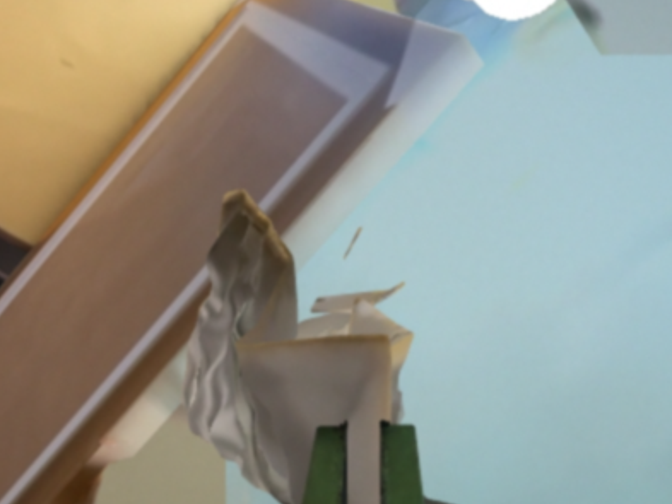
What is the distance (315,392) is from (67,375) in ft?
0.882

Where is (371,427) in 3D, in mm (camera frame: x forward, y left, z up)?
(112, -8, -39)

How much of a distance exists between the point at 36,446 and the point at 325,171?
0.237 meters

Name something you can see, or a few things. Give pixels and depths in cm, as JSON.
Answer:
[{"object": "grey cloth rag", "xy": [277, 376], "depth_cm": 12.1}]

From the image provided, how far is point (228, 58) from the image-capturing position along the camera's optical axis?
43.8 cm

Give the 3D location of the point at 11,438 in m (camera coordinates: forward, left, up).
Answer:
(0.342, 0.207, -0.119)

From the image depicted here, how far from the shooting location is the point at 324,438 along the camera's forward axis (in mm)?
108

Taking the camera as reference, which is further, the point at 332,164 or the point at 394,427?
the point at 332,164

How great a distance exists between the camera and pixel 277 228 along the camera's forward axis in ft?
0.750

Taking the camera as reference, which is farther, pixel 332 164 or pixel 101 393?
pixel 101 393

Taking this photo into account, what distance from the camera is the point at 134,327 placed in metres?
0.295

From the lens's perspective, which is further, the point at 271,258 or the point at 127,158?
the point at 127,158

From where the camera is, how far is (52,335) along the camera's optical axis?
1.274 ft

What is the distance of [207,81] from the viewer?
44.7cm

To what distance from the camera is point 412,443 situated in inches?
4.12

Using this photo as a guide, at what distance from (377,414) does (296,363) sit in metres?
0.022

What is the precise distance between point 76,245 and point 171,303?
23.8 cm

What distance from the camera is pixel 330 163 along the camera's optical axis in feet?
0.739
